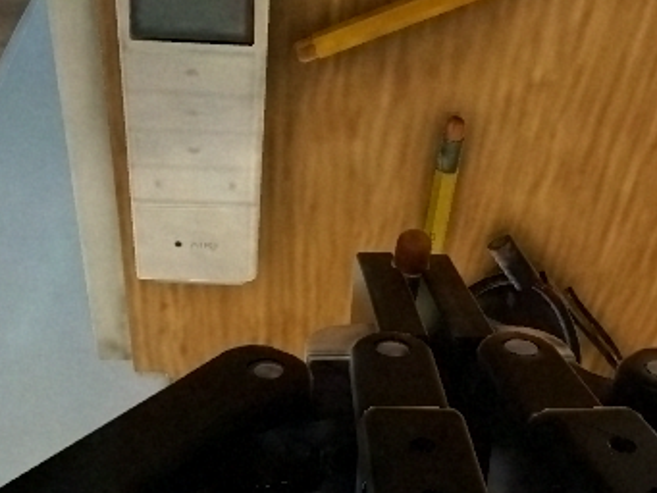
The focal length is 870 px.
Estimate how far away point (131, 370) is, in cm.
37.4
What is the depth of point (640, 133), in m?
0.293
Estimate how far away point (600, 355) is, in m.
0.367
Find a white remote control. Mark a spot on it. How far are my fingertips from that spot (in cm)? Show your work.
Where the fingertips would meet: pixel (398, 298), depth ≈ 17.0 cm
White remote control: pixel (207, 20), depth ≈ 24.6 cm
Ahead = object depth − fingertip depth = 24.6 − 17.0 = 7.6 cm
Right of the fingertips ≈ -4.5 cm
Down from the fingertips ≈ -7.4 cm
Straight-line distance = √(ahead² + right² + down²) = √(7.6² + (-4.5)² + (-7.4)²) = 11.5 cm
